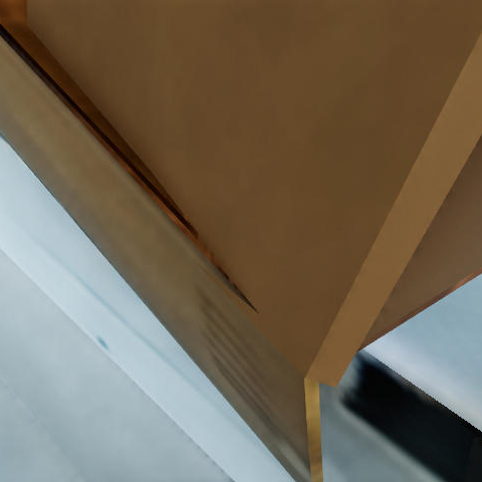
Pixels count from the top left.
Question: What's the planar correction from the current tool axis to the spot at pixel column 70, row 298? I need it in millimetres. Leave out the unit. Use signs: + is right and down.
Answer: (-50, 46)

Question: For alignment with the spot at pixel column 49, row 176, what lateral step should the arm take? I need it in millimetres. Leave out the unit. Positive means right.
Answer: -40

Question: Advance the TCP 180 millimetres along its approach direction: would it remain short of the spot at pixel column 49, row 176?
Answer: No

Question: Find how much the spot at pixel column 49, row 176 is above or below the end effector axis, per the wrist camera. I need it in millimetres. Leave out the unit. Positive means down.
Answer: -21

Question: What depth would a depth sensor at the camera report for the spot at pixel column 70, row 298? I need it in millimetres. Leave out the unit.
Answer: 257

